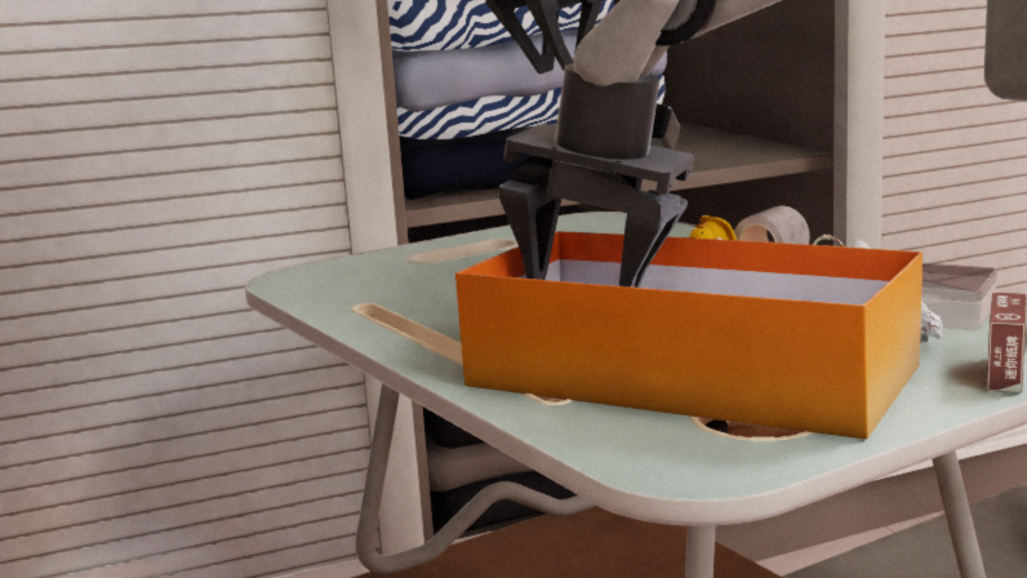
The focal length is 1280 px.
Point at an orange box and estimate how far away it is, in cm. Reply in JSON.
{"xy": [837, 343], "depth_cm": 65.2}
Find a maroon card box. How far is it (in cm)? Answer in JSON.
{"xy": [999, 372], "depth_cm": 71.3}
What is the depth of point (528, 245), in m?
0.783
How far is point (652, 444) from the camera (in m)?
0.671
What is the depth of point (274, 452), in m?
1.406
